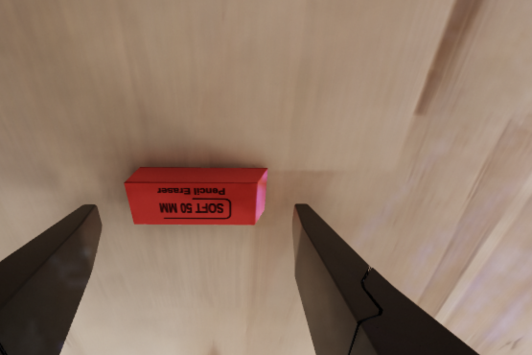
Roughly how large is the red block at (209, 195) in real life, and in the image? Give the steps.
True span ≈ 4.4 cm
Opposite edges: (126, 195), (265, 196)
Span in the image = sqrt((265 - 126)^2 + (196 - 195)^2) = 139 px
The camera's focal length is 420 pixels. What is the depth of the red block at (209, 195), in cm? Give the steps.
Depth = focal length * true span / span in the image = 420 * 4.4 / 139 = 13.3 cm
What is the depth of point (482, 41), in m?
0.103
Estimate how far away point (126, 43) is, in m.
0.104
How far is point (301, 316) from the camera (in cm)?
19.7
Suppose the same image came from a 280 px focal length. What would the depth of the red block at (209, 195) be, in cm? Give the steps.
Depth = focal length * true span / span in the image = 280 * 4.4 / 139 = 8.9 cm
